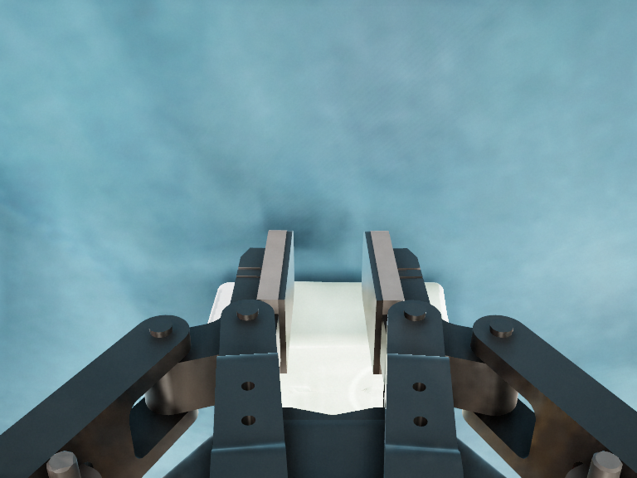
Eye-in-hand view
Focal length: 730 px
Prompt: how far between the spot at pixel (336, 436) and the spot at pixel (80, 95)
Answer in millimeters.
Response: about 107 millimeters

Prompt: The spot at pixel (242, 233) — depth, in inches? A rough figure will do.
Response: about 8 inches

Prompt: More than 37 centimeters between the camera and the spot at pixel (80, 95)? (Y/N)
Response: N

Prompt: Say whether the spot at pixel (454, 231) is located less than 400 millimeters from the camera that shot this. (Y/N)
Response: Y

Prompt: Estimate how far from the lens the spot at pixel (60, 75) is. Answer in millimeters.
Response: about 177 millimeters

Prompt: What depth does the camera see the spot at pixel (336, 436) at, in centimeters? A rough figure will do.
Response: about 13 centimeters

